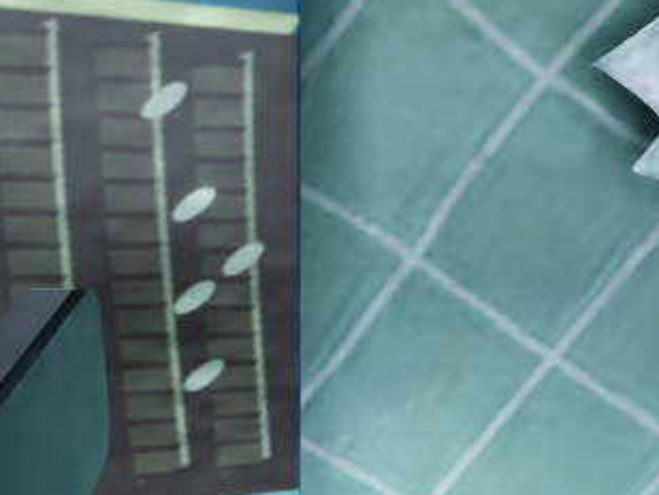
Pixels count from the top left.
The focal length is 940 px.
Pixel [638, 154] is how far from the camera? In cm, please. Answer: About 18.5 centimetres.
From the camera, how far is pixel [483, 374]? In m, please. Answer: About 0.200 metres.
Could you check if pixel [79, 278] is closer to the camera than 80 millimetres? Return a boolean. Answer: False
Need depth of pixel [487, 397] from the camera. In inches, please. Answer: About 7.9 inches.
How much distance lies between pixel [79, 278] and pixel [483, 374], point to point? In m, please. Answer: About 0.093 metres.
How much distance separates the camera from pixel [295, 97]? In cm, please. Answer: About 14.1 centimetres.
